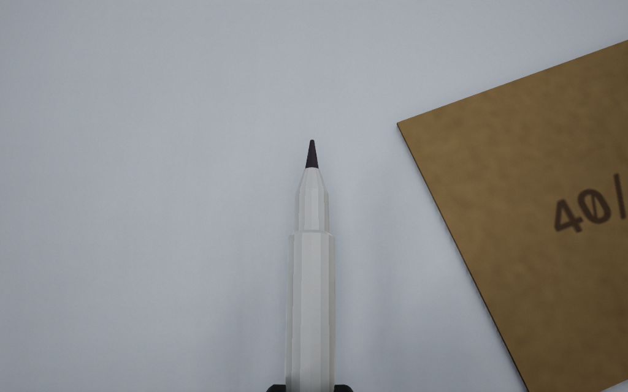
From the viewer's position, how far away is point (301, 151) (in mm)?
169

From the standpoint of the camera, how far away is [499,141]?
0.17 m

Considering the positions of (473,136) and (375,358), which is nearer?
(375,358)

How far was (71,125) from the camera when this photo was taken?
0.566ft

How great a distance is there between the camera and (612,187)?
0.16 meters

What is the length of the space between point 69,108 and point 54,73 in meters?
0.01

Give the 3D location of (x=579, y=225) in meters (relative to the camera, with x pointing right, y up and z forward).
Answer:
(0.080, -0.009, 0.159)

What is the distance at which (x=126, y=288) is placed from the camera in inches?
6.10

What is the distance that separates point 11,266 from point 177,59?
0.08m

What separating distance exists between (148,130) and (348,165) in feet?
0.21

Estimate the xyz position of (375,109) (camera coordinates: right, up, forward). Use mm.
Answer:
(20, 28, 174)

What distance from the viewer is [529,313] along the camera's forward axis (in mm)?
151

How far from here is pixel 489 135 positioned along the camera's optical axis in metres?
0.17

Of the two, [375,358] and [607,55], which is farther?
[607,55]

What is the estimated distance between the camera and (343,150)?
16.9 centimetres

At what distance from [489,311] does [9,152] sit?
155 millimetres

